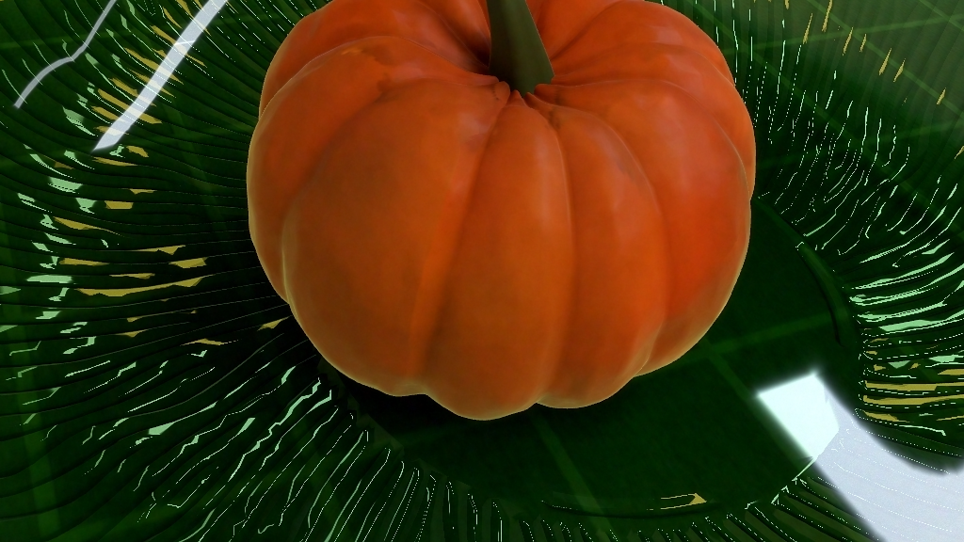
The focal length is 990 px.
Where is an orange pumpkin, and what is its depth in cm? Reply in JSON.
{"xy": [478, 278], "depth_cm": 13.3}
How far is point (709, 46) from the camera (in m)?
0.159
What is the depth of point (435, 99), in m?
0.138
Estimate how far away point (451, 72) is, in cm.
14.8
